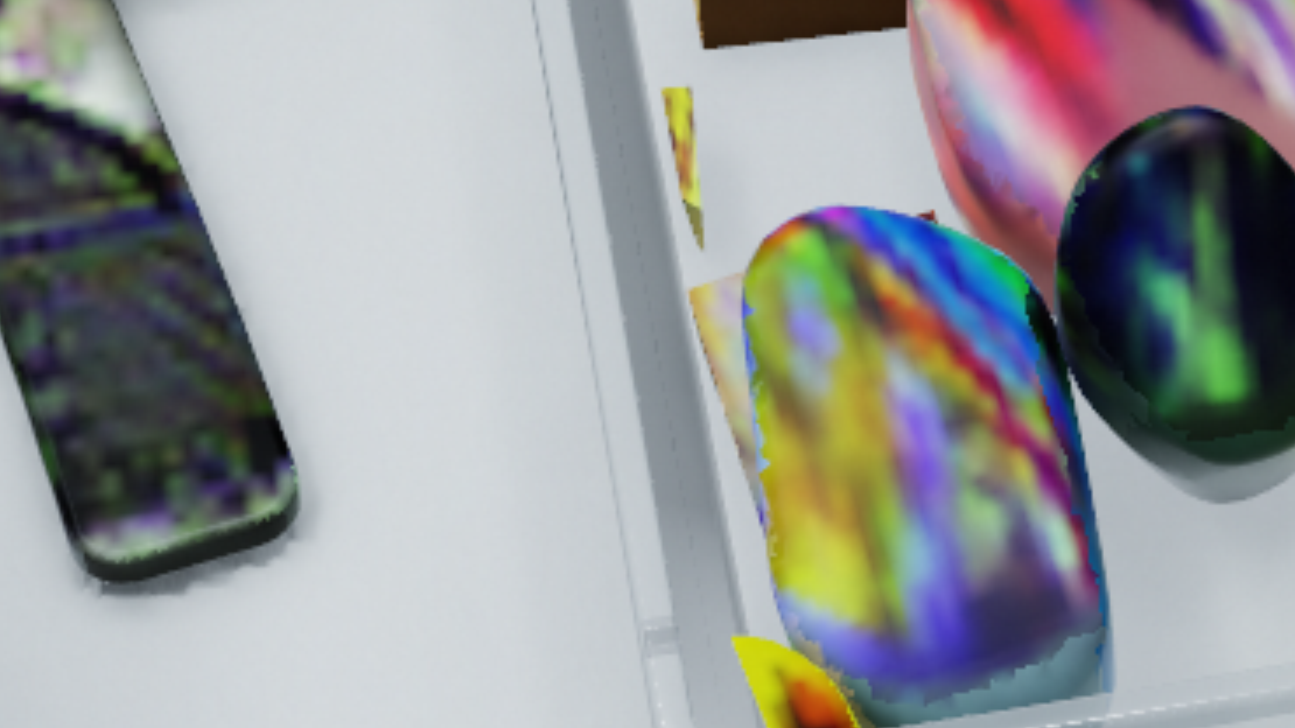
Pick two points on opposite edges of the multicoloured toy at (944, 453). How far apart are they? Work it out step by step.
Actual span ≈ 6.1 cm
Edges: (760, 484), (1081, 430)
Span in the image = √((1081 − 760)² + (484 − 430)²) = 326 px
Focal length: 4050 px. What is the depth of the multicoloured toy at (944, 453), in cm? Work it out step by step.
Distance from the camera = focal length × actual span / span in the image = 4050 × 6.1 / 326 = 75.8 cm
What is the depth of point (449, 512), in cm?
79.5
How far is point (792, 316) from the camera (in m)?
0.75
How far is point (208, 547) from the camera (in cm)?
77.9
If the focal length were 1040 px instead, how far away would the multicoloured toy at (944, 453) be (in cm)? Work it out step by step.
Distance from the camera = focal length × actual span / span in the image = 1040 × 6.1 / 326 = 19.5 cm
